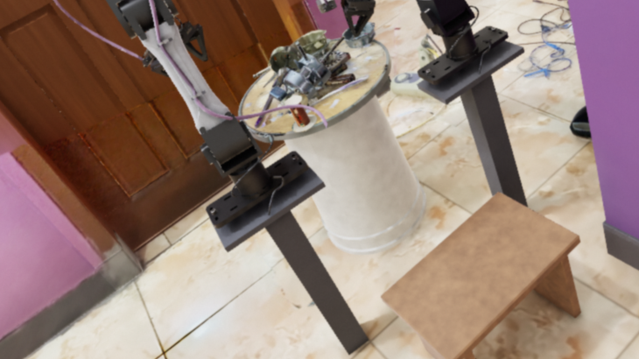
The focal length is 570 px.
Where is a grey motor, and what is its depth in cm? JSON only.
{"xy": [312, 76], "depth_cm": 128.5}
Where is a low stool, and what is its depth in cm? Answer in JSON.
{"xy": [473, 257], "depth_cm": 111.8}
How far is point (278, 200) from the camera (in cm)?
106.5
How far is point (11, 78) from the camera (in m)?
1.548
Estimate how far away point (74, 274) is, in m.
1.685
